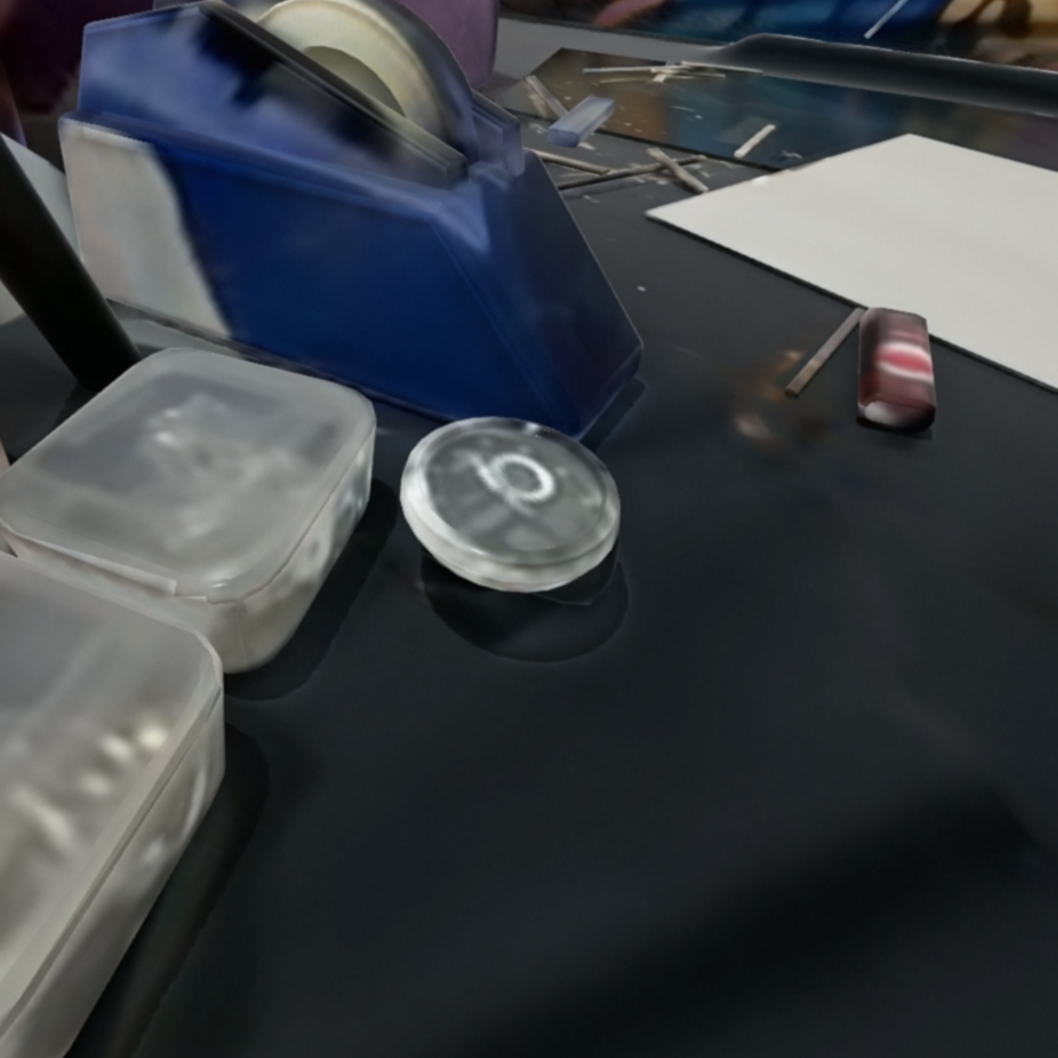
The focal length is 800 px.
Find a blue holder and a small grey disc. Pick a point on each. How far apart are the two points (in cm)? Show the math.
Blue holder: pixel (323, 228), depth ≈ 22.3 cm
Small grey disc: pixel (552, 533), depth ≈ 16.7 cm
Offset in the image plane ≈ 9.9 cm
Depth offset = 22.3 - 16.7 = 5.6 cm
Distance = sqrt(offset in the image plane^2 + depth offset^2) = sqrt(9.9^2 + 5.6^2) = 11.4 cm
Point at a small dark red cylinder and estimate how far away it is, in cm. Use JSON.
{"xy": [884, 376], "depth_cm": 25.0}
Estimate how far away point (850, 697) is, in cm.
16.7
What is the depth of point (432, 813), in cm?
14.6
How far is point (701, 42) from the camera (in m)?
0.75
